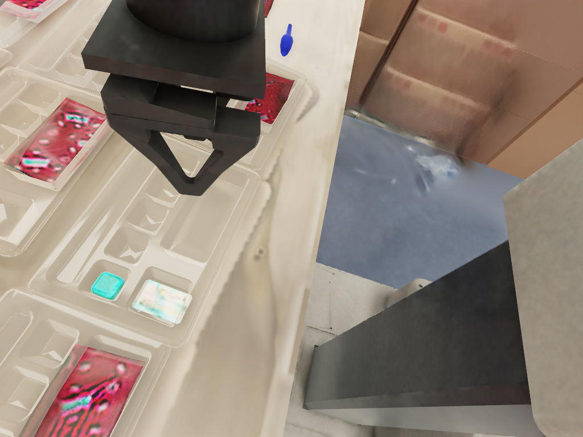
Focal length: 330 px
depth from camera for the point at (510, 214)
Spell it out. -> two hundred forty-one millimetres
Give an estimate of the distance between the point at (491, 429) and the blue utensil at (287, 44). Spell it out. -> four hundred sixty-seven millimetres
Going by depth from the camera, is the blue utensil at (287, 44) the nearer one relative to the point at (78, 133)? -> no
I'm trying to figure out if the point at (111, 405) or the point at (497, 260) is closer to the camera. Which? -> the point at (111, 405)
Work out how far the point at (189, 100) is from the camera's viewpoint. Spell it out. -> one hundred forty-nine millimetres
is the camera less than 200 millimetres away from the point at (491, 429) -> no
